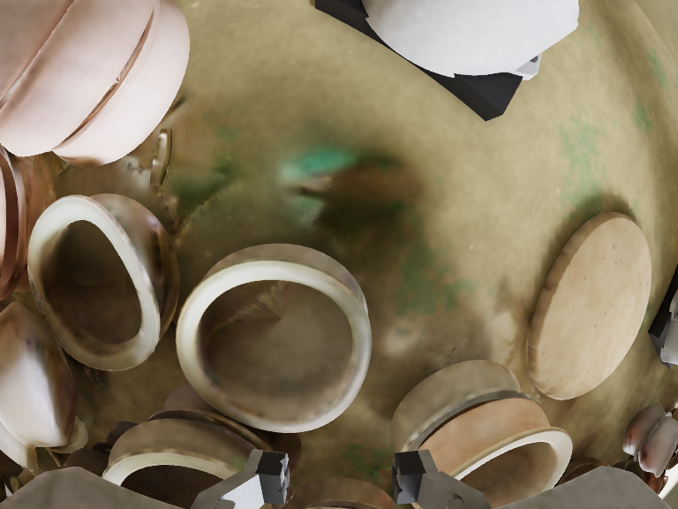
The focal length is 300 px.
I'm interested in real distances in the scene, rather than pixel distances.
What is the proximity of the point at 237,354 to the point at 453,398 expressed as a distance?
173 millimetres

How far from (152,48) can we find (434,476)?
26.8cm

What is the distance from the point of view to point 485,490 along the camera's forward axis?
0.639 ft

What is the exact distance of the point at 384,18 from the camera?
0.514ft

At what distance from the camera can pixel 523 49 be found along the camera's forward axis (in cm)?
13.9

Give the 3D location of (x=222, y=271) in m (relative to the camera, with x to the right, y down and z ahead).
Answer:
(-0.065, 0.010, 0.158)

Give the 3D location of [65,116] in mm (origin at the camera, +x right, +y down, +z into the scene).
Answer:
(-147, -74, 100)

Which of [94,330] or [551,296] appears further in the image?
[551,296]

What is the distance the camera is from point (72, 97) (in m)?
0.095

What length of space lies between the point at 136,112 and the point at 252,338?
0.632ft

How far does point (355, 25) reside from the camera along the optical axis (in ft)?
0.610

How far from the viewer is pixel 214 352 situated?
20.9cm

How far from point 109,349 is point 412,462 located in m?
0.218

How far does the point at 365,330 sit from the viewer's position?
0.566 feet

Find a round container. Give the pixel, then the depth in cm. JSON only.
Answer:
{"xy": [72, 269], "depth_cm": 19.4}

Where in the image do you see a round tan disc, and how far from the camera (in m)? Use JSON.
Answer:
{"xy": [587, 339], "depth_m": 0.240}

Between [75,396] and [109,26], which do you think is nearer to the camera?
[109,26]

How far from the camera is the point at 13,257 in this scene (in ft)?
0.631

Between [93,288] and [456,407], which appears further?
[93,288]
